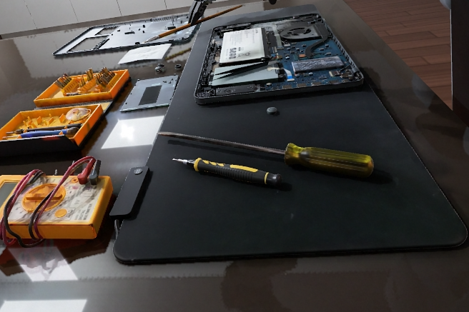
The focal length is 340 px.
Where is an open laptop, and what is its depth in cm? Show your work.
Location: (309, 44)
Edges: (202, 65), (345, 50)
Apparent span = √((345 - 202)² + (65 - 50)²) = 144 px
Physical span ≈ 25.5 cm
Distance from the camera = focal length · physical span / apparent span = 340 · 25.5 / 144 = 60.2 cm
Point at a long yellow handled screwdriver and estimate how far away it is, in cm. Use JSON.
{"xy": [343, 160], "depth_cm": 33.5}
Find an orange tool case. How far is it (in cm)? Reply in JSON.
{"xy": [105, 93], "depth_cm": 58.8}
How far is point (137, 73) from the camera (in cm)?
69.7
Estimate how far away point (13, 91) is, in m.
0.726
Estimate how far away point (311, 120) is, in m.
0.439
